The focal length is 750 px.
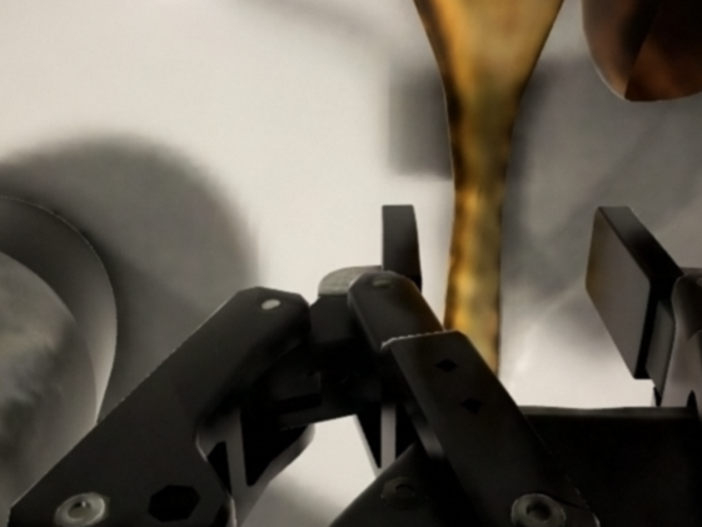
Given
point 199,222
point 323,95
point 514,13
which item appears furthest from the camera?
point 199,222

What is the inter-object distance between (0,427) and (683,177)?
195mm

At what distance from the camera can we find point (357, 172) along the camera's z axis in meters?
0.226

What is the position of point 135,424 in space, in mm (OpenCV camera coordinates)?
(-27, 20, 94)

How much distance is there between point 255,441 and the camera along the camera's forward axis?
4.92 inches

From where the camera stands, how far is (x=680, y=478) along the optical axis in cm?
8.8

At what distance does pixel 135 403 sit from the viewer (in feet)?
0.323

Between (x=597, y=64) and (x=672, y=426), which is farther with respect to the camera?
(x=597, y=64)

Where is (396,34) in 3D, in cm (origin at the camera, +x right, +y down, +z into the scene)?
(1.2, -6.3, 20.6)

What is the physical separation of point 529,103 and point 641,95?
0.166 feet

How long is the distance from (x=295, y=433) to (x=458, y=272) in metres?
0.118

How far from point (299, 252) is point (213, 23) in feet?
0.246

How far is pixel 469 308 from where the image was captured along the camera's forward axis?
240 mm

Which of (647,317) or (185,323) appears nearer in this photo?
(647,317)

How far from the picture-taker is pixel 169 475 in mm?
86

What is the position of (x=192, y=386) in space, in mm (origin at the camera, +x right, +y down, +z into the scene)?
(-21, 17, 102)

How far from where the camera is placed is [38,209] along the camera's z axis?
229 mm

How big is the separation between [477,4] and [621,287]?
8.8 cm

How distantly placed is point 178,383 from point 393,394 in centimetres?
2.9

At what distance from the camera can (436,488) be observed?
8.7 centimetres

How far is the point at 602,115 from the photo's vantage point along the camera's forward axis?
0.216 meters

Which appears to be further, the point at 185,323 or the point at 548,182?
the point at 185,323

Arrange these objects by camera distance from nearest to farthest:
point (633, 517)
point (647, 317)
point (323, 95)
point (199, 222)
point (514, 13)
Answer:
point (633, 517) < point (647, 317) < point (514, 13) < point (323, 95) < point (199, 222)
